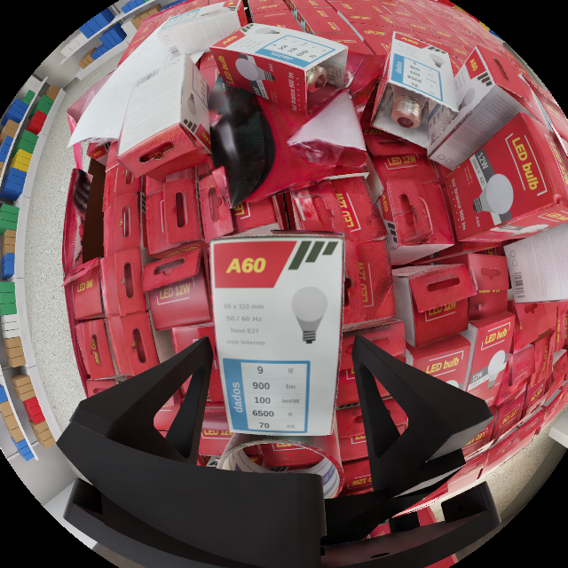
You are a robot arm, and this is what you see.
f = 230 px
Q: Give the along-axis distance from the fingertip plane to the loose box located at 283,68. Report lengths in centimetres. Number only.
A: 8.2
Q: how far in front of the tool tip is the open box located at 404,71, along the approach
Report lengths in centimetres. Number only.
A: 7.2
Q: If the end effector should aim straight at the loose box located at 283,68, what in-plane move is needed? Report lengths in centimetres.
A: 0.1 to the right, 16.8 up
Q: Tell me whether the red box located at 89,300 or pixel 461,196 is closer to the end effector's fingertips.
A: pixel 461,196
Q: how far till the fingertips are even with pixel 106,122
Report lengths in centimetres. Number only.
A: 15.8
